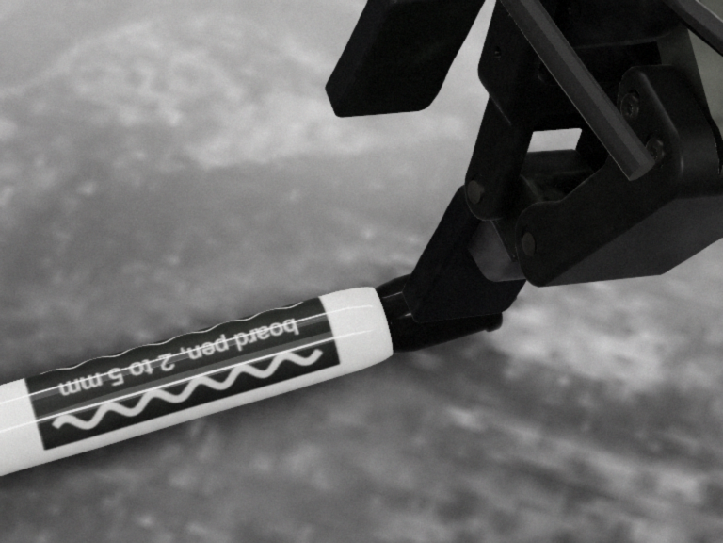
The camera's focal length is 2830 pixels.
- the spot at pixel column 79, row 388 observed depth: 0.582m
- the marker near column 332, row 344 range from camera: 0.588m
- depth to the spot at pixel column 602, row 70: 0.504m
